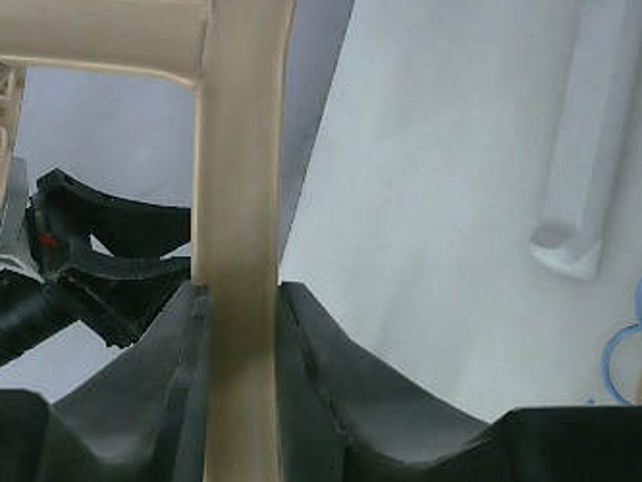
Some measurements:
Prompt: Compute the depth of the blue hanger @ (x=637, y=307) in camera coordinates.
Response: approximately 39 cm

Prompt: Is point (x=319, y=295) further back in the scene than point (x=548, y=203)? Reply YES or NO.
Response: YES

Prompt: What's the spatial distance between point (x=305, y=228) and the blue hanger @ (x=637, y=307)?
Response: approximately 38 cm

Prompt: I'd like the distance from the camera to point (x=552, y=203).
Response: approximately 47 cm

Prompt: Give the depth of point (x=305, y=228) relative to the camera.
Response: approximately 74 cm

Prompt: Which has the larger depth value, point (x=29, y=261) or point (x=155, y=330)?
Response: point (x=29, y=261)

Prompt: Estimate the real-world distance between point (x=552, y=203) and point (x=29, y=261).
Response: approximately 31 cm

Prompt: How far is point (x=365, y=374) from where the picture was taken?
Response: approximately 10 cm

